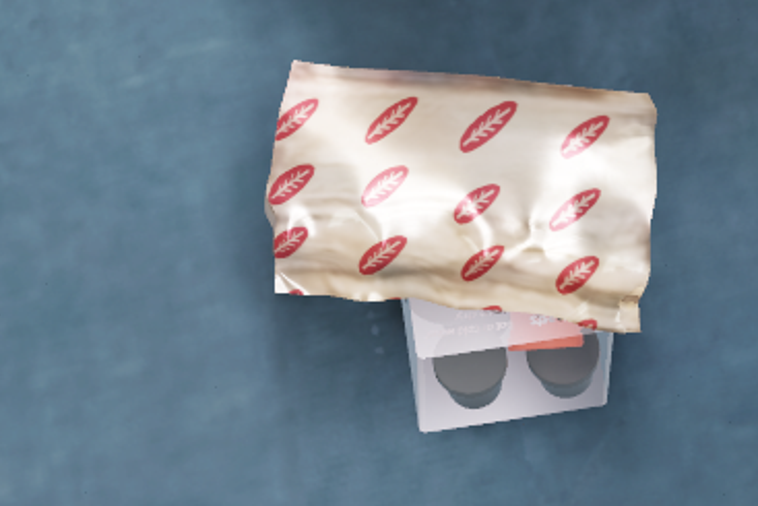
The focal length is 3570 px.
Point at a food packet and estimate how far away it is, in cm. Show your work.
Position in the image: (552, 180)
Edges: (270, 173), (650, 215)
Apparent size = √((650 − 270)² + (215 − 173)²) = 382 px
Real size ≈ 14.8 cm
Depth = focal length × real size ÷ apparent size = 3570 × 14.8 ÷ 382 = 138.3 cm
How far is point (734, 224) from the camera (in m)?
1.491
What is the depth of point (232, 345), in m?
1.468
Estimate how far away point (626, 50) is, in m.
1.526
